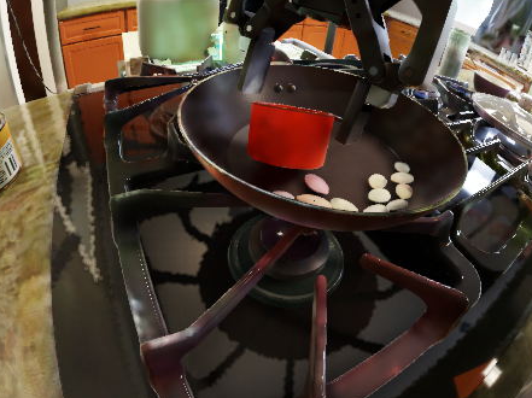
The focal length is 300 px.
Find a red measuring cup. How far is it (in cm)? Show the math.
Position in the image: (268, 128)
Endpoints: (249, 130), (327, 143)
Apparent size = √((327 − 249)² + (143 − 130)²) = 79 px
Real size ≈ 4.8 cm
Distance = focal length × real size / apparent size = 300 × 4.8 / 79 = 18.2 cm
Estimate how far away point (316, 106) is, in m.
0.280
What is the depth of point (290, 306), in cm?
18.7
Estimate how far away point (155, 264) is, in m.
0.201
